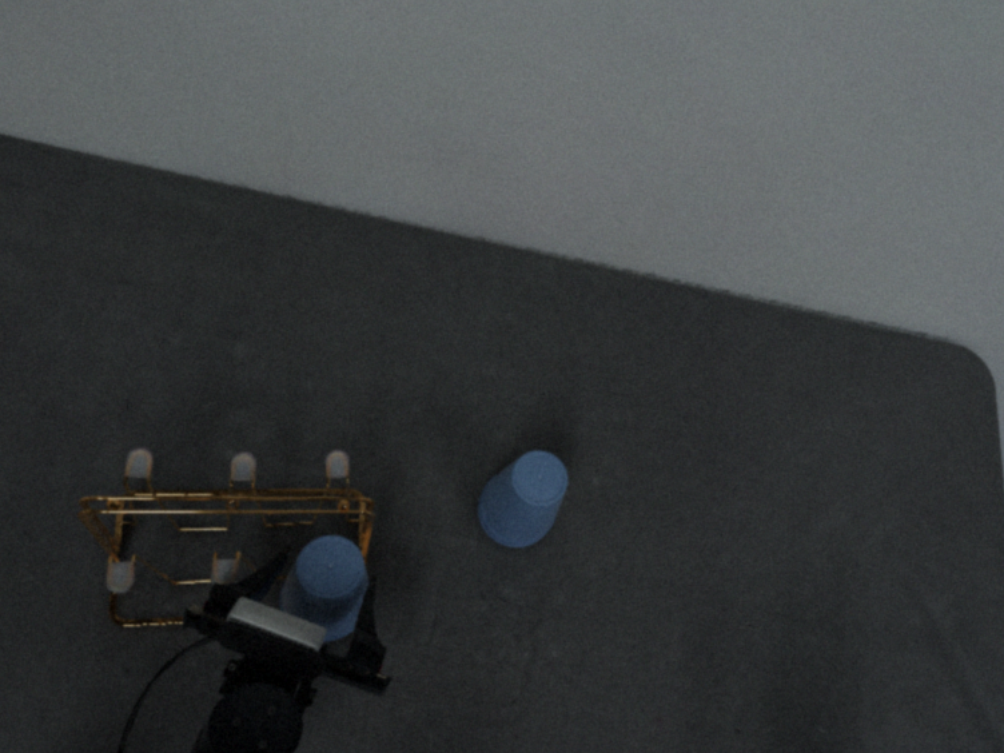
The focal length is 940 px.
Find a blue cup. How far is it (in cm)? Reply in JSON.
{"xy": [526, 481], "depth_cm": 92.2}
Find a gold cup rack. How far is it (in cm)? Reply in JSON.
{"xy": [222, 570], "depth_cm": 79.5}
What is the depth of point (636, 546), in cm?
106.5
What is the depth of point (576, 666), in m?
0.994
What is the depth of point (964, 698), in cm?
111.3
